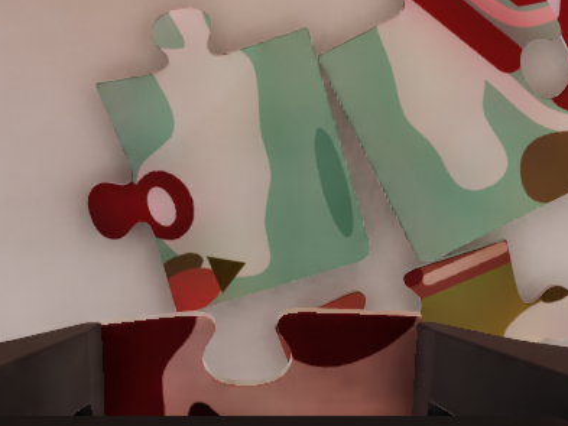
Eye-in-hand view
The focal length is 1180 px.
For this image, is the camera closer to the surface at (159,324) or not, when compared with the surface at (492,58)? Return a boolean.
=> true
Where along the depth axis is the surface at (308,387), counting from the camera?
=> 17.1 centimeters
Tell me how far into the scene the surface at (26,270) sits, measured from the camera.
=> 24.8 centimeters
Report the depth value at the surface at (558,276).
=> 25.7 centimeters
